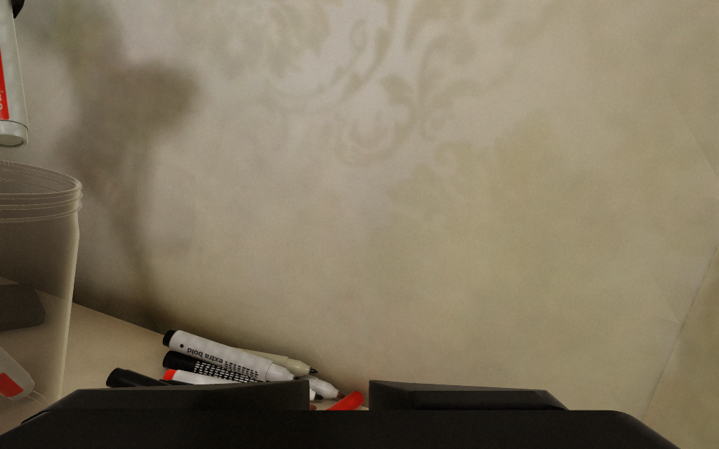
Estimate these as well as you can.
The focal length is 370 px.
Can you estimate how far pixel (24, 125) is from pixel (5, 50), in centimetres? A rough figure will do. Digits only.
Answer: 4
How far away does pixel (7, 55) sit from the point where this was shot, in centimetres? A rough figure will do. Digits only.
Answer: 19
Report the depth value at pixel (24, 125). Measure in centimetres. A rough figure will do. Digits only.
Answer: 19
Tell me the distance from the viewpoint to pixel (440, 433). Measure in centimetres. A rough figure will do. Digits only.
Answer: 4
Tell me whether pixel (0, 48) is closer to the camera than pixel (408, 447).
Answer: No.
